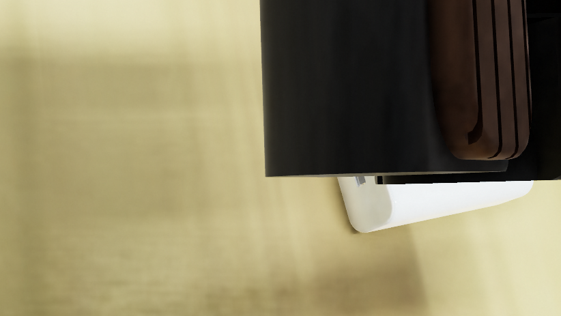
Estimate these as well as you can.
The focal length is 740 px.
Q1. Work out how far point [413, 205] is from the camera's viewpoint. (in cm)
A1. 18.6

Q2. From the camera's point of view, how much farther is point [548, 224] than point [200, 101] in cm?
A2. 3.5

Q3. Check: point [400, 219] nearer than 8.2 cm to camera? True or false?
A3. False

